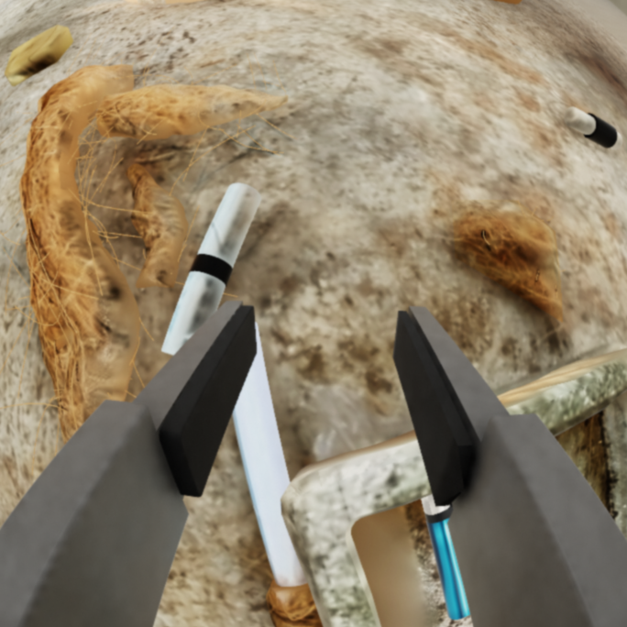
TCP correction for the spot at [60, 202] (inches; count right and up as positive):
(-4.7, +1.6)
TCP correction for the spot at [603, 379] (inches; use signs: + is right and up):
(+4.5, -1.2)
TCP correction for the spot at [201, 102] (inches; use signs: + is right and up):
(-2.9, +3.5)
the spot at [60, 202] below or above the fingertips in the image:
above
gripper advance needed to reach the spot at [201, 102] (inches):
4.9
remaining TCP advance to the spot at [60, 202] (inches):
2.0
